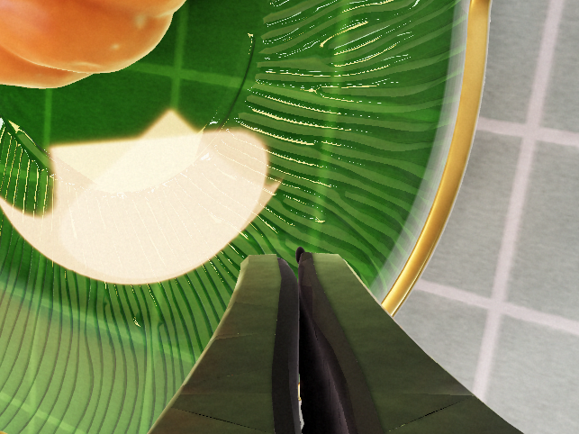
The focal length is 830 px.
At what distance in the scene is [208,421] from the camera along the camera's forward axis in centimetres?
7.2

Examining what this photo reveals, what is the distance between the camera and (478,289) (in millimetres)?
189

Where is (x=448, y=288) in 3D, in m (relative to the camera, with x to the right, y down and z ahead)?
(0.037, 0.017, 0.192)

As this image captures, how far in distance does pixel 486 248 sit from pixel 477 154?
0.069 ft

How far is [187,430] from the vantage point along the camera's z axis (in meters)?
0.071

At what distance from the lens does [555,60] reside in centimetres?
17.4

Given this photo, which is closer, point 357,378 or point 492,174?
point 357,378

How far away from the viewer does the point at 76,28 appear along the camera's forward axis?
17.6 cm

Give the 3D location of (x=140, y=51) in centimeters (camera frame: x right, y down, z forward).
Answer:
(-3.5, -3.9, 19.5)

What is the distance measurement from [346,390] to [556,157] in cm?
11.5

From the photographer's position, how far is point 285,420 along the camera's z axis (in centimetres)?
7.2

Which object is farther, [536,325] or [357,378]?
[536,325]

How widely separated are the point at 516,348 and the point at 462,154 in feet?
0.200

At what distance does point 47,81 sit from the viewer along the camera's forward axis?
198mm

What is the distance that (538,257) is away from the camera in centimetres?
18.1

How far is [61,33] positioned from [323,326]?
0.369ft

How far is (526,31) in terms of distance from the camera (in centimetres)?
17.6

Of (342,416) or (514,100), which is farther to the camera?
(514,100)

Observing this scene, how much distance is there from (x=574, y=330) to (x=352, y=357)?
0.112 meters

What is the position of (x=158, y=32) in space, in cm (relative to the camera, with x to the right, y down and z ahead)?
(-3.1, -4.3, 19.5)

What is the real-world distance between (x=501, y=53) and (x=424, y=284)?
0.055 meters
